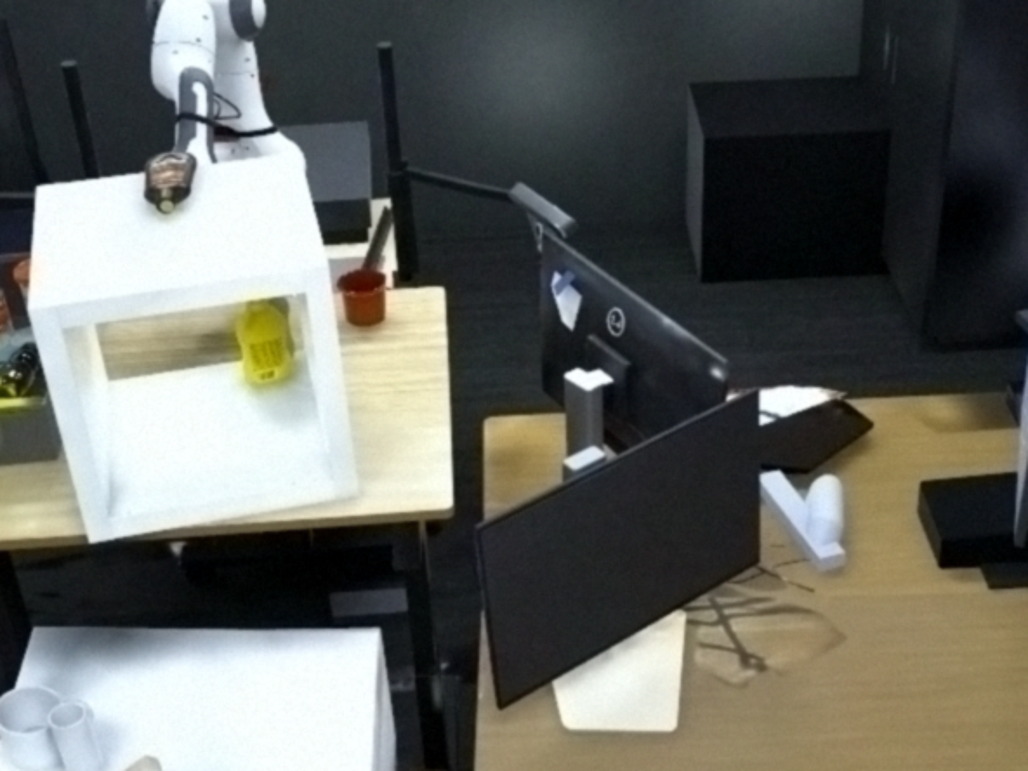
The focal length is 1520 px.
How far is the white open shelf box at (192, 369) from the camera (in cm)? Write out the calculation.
Actual size ≈ 46.7 cm
Opposite edges: (165, 213), (218, 519)
Size in pixels = sqrt((218 - 165)^2 + (519 - 213)^2) = 311 px
Depth = focal length * actual size / size in pixels = 1520 * 46.7 / 311 = 228.2 cm
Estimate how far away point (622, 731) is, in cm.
230.3
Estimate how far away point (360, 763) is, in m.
1.995
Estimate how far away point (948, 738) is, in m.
2.288
